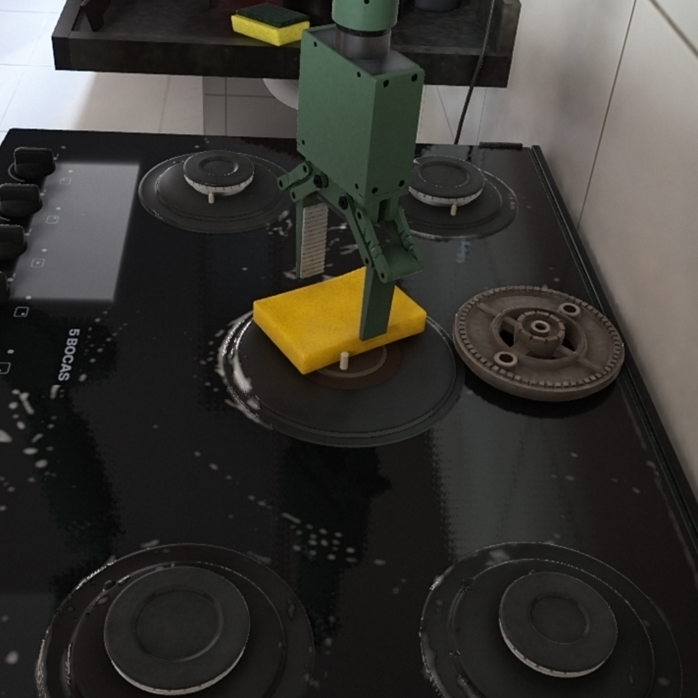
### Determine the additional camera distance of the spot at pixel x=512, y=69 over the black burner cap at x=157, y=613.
69.7 cm

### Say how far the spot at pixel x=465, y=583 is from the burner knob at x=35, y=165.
62.8 cm

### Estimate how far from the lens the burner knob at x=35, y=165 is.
99.5 cm

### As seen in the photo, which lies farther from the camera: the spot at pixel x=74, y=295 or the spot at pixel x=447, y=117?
The spot at pixel x=447, y=117

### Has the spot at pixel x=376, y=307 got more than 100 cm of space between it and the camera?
No

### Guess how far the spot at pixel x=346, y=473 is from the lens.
71.0 cm

